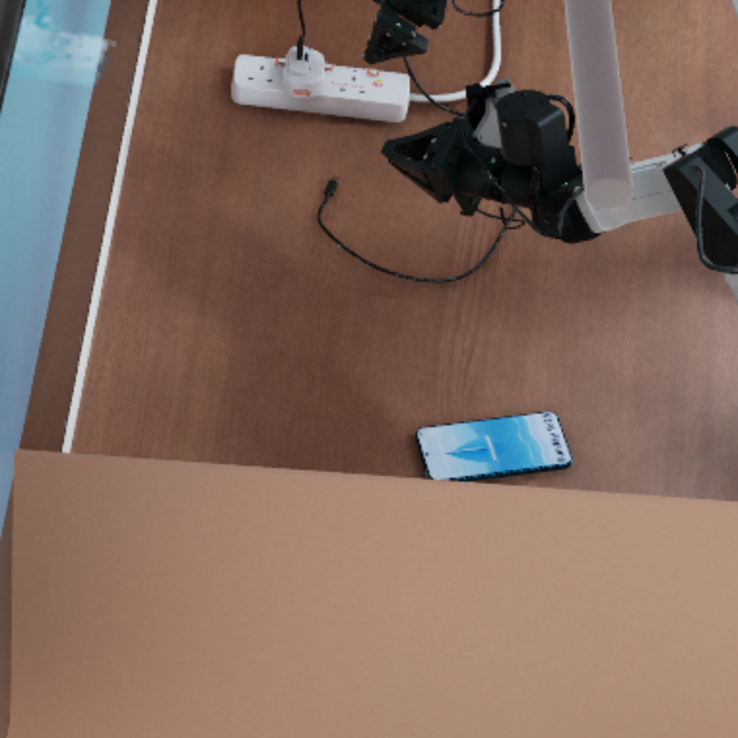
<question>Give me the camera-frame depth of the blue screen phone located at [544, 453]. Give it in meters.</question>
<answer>3.83 m.</answer>
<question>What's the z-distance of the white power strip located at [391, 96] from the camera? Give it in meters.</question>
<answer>4.14 m.</answer>
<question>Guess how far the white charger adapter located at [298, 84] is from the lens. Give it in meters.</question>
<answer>4.11 m.</answer>
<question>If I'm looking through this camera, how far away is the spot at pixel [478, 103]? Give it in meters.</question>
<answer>3.86 m.</answer>
